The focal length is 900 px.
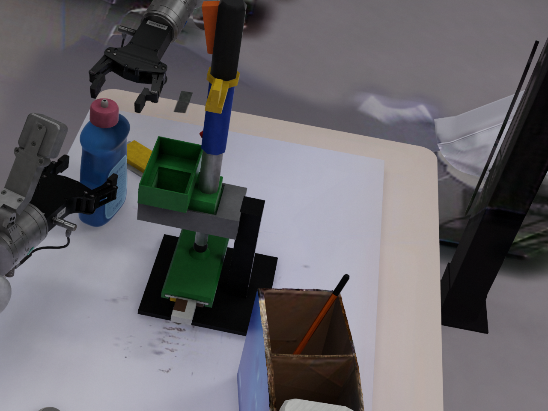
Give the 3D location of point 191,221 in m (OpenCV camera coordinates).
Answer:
(-0.102, 0.020, 1.110)

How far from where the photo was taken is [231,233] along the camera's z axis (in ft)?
3.649

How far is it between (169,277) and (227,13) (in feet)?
1.214

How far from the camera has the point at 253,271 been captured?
1250mm

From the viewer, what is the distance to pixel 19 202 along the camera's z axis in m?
1.003

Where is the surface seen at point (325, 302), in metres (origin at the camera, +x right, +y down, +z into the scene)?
(0.060, 0.112, 1.043)

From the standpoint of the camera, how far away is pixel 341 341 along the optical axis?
1.017 metres

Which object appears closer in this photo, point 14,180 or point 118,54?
point 14,180

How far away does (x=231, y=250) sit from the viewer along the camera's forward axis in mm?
1274

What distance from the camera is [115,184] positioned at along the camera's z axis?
1.191 m

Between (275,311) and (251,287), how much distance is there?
183 millimetres

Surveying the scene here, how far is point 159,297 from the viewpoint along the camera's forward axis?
3.898 ft

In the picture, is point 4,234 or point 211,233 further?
point 211,233

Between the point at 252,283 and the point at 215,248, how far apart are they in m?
0.078

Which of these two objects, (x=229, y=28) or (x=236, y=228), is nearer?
(x=229, y=28)

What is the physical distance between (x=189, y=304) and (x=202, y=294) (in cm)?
2.2

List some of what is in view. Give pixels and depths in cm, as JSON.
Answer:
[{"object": "green grey apparatus", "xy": [171, 162], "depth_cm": 113.9}, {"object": "pink cap", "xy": [101, 116], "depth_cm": 117.3}, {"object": "handle", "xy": [223, 39], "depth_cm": 95.7}]

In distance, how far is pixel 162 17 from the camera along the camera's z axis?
1257mm
